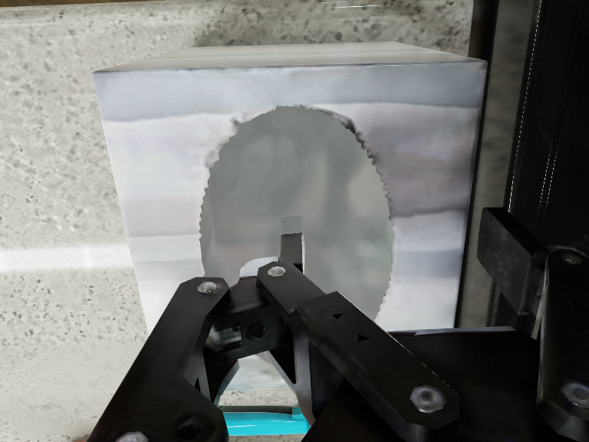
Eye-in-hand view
Query: Who is nearer to the camera, the spot at (231, 316) or the spot at (90, 370)? Use a full sentence.
Result: Of the spot at (231, 316) and the spot at (90, 370), the lower depth value goes to the spot at (231, 316).
Query: The cyan knife at (256, 426) is how far from the camera? In inches, please. Use a full sentence.
Result: Relative to the camera, the cyan knife at (256, 426) sits at a depth of 13.4 in.
Query: Which lies at the greater depth: the spot at (162, 289) or the spot at (205, 385)? Use a full sentence.
Result: Of the spot at (162, 289) and the spot at (205, 385), the one farther from the camera is the spot at (162, 289).
Query: Need depth of the spot at (210, 3) from the camera. In inches, please. Use a full sentence.
Result: From the lens, the spot at (210, 3) is about 9.2 in away.
